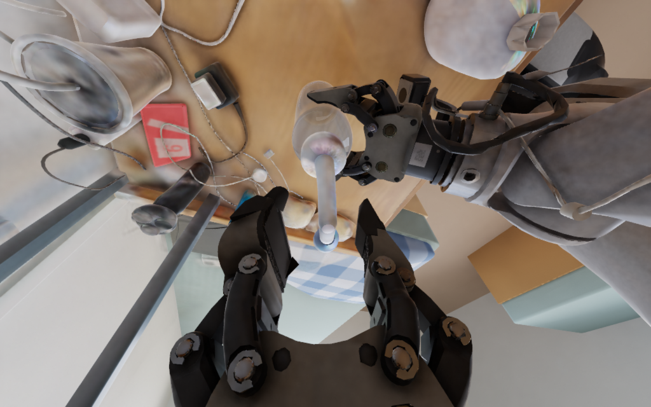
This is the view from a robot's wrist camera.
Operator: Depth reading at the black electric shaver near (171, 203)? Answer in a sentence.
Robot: The black electric shaver near (171, 203) is at a depth of 0.291 meters.
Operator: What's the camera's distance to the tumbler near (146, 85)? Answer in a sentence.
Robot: The z-distance from the camera to the tumbler near (146, 85) is 0.235 meters.
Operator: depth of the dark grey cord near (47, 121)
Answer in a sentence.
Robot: Along the camera's viewing axis, the dark grey cord near (47, 121) is 0.219 meters out.
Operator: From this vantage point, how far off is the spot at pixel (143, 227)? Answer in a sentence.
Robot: The camera is separated from the spot at pixel (143, 227) by 0.277 meters.
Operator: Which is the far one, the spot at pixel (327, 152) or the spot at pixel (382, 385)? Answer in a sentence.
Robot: Seen from the camera, of the spot at pixel (327, 152) and the spot at pixel (382, 385) the further one is the spot at pixel (327, 152).
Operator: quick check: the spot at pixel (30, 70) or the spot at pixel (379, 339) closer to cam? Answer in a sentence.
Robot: Between the spot at pixel (30, 70) and the spot at pixel (379, 339), the one that comes first in depth is the spot at pixel (379, 339).
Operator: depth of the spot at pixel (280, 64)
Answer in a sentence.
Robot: The distance between the camera and the spot at pixel (280, 64) comes out to 0.283 meters.
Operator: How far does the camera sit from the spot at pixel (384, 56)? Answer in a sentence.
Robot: Along the camera's viewing axis, the spot at pixel (384, 56) is 0.281 meters out.
